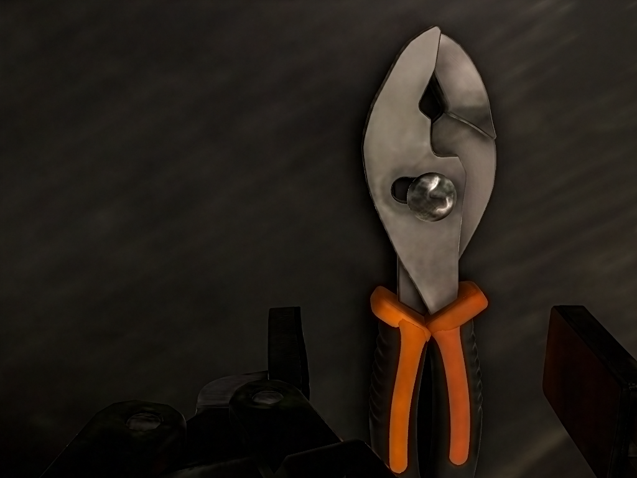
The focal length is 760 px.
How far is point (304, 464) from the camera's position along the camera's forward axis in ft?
0.31

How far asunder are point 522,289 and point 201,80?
0.11 meters

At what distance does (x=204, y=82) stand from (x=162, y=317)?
0.07 m

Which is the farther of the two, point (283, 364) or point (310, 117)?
point (310, 117)

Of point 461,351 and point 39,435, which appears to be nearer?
point 461,351

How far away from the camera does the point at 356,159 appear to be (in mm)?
205

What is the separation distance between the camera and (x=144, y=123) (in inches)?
7.93

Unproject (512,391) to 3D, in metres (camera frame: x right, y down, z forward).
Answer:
(0.057, 0.045, 0.225)

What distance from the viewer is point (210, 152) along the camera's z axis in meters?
0.20

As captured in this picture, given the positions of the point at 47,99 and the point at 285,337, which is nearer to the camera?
the point at 285,337

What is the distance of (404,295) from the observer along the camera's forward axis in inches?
8.18

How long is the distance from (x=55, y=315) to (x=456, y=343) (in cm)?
11.2

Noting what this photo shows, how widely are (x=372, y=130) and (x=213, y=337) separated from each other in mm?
76

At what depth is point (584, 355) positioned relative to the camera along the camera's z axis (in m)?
0.14

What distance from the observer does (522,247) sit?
21.2 cm

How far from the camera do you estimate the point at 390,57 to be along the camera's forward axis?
0.648 ft

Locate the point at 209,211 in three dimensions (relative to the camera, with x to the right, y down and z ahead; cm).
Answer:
(-3.0, -0.7, 20.8)
